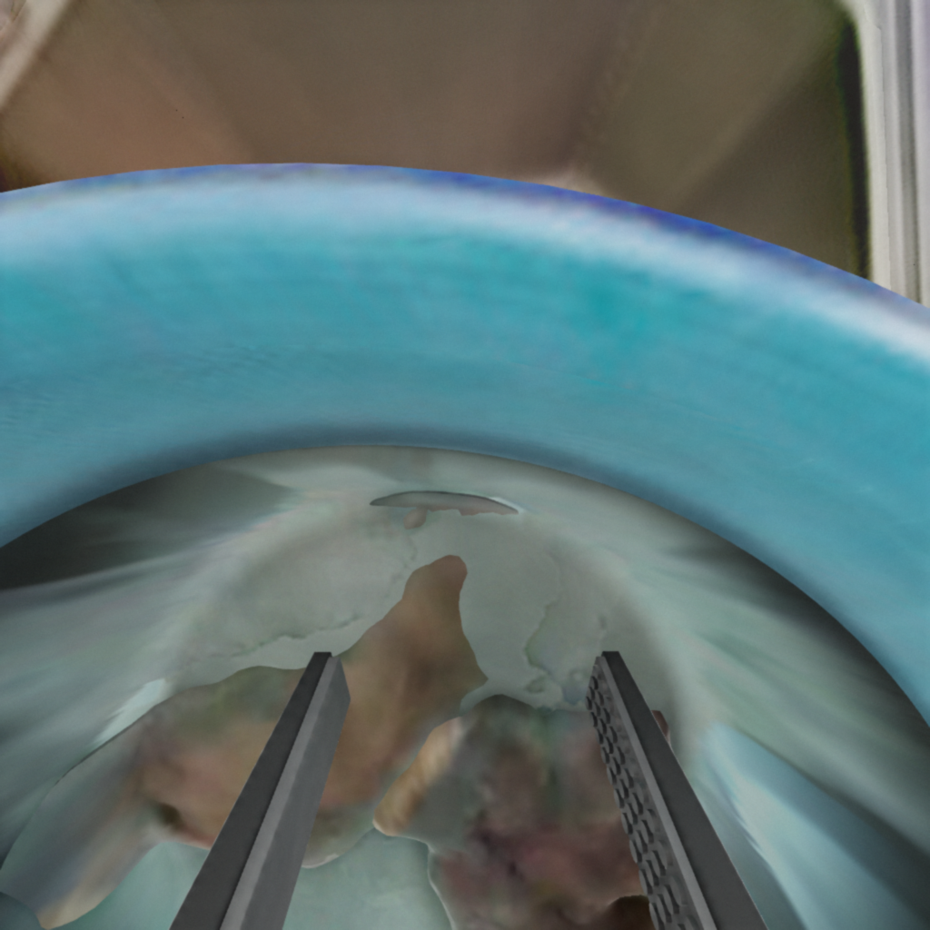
[request] Is the target, the spot at pixel column 262, row 493, left or right of where the fingers are?
[reply] left
[request] tool tip to the spot at pixel column 463, row 568, in tool frame
(Unit: centimeters) Roughly is fine.
[reply] left: 0 centimeters / up: 1 centimeter / forward: 3 centimeters
[request] How far is the spot at pixel column 485, row 608 from me, looking through this camera in centimeters? Roughly is fine.
[reply] 13 centimeters
[request] For the tool to point directly at the spot at pixel column 262, row 493, does it move up or down in the camera picture?
[reply] up
[request] How much distance separates the camera from the spot at pixel column 262, row 493 in centimeters? Roughly is fine.
[reply] 9 centimeters
